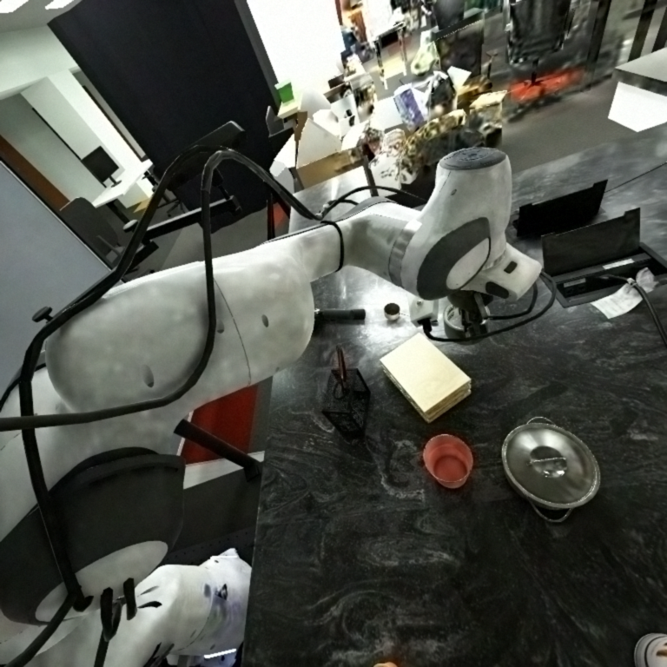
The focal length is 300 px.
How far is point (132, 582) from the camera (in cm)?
18.9
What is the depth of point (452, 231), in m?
0.324
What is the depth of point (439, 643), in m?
0.420
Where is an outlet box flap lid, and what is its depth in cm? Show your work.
Location: (597, 247)
Edge pixels: (588, 225), (598, 263)
Size in pixels = √((598 - 588)² + (263 - 225)²) = 39 px
True size ≈ 9.5 cm
Depth = focal length × true size / size in pixels = 300 × 9.5 / 39 = 73.1 cm
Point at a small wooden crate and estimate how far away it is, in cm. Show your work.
Location: (407, 366)
Edge pixels: (401, 344), (453, 406)
Size in pixels = √((453 - 401)² + (406 - 344)²) = 81 px
True size ≈ 16.5 cm
Depth = focal length × true size / size in pixels = 300 × 16.5 / 81 = 61.1 cm
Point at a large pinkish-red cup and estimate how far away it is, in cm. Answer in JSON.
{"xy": [446, 458], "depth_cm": 55.6}
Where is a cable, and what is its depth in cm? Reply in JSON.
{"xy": [643, 280], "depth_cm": 59.6}
